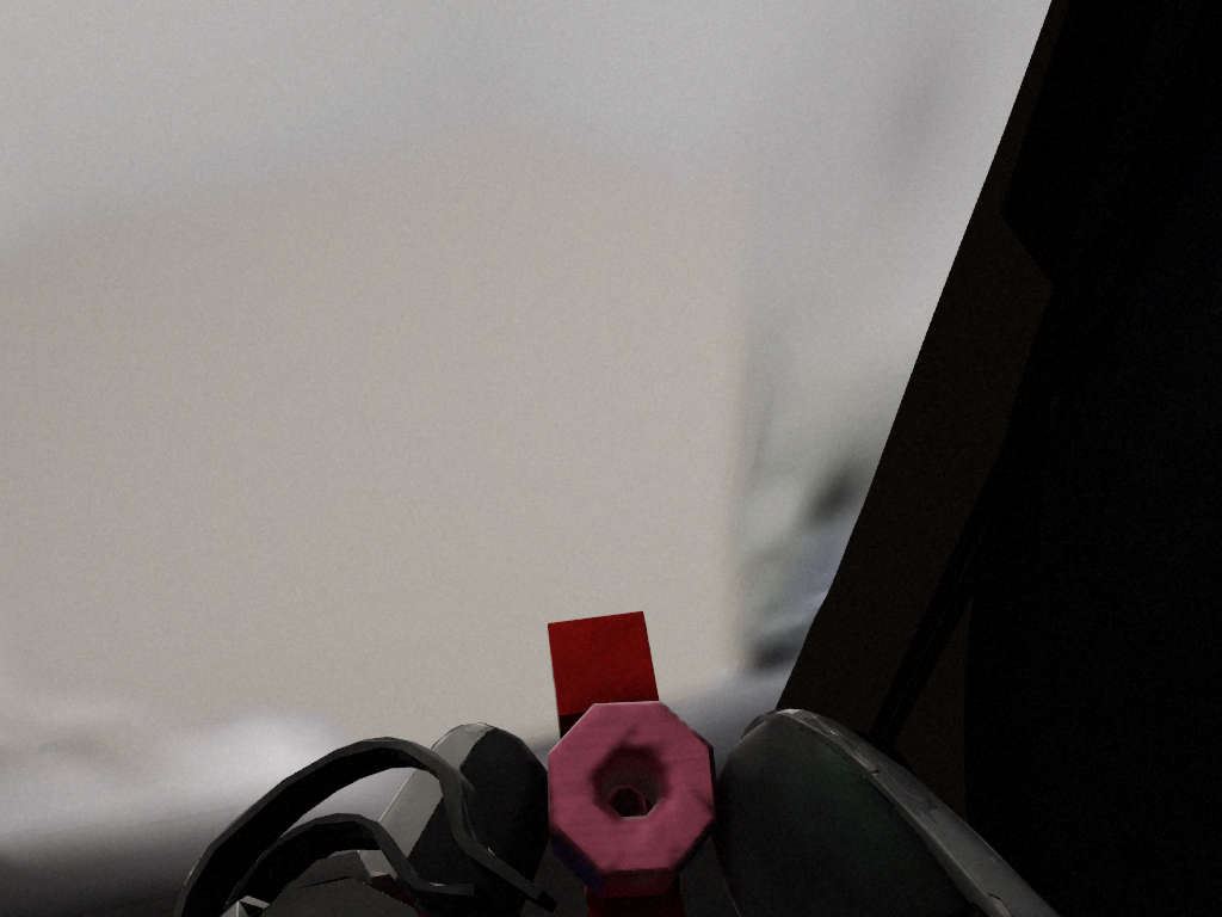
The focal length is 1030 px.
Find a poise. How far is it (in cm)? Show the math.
Position in the image: (687, 806)
Edge pixels: (628, 702), (638, 895)
Size in the image = √((638 - 628)² + (895 - 702)²) = 193 px
Actual size ≈ 2.7 cm
Distance from the camera = focal length · actual size / size in the image = 1030 · 2.7 / 193 = 14.4 cm
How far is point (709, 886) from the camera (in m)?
0.300
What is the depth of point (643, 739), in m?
0.136
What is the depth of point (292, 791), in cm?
7.9
